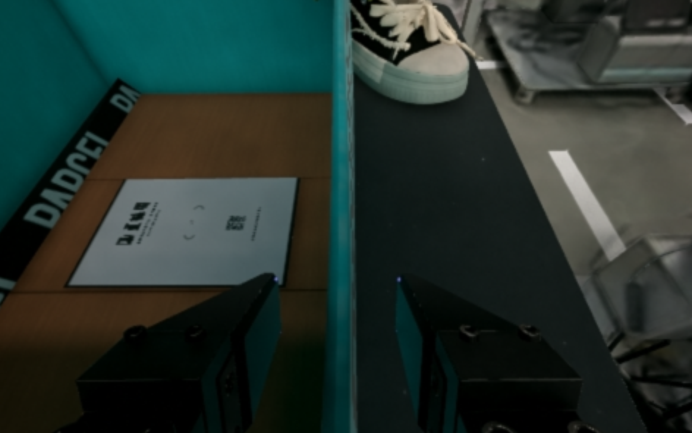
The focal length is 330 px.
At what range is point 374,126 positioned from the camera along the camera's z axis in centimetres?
36.3

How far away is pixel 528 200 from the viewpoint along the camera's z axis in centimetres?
29.7

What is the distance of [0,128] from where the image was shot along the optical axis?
10.67 inches

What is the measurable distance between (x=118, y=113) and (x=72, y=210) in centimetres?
13.1

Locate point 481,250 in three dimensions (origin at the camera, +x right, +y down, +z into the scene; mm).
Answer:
(112, 28, 267)

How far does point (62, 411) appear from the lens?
20.0 cm

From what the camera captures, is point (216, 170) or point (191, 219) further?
point (216, 170)

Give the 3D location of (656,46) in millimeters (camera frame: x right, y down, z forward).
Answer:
(1302, -713, 1365)

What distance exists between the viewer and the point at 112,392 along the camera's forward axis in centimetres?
4.9

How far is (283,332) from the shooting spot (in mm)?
226

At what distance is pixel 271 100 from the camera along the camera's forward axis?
38.8 centimetres

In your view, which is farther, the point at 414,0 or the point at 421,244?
the point at 414,0

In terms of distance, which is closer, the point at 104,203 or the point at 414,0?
the point at 104,203

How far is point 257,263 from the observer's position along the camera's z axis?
25.7 cm

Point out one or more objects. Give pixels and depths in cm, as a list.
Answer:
- white paper card (200,220): 28.2 cm

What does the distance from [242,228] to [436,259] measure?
0.163 m

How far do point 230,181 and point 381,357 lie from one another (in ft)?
0.676

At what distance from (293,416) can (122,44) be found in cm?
40.1
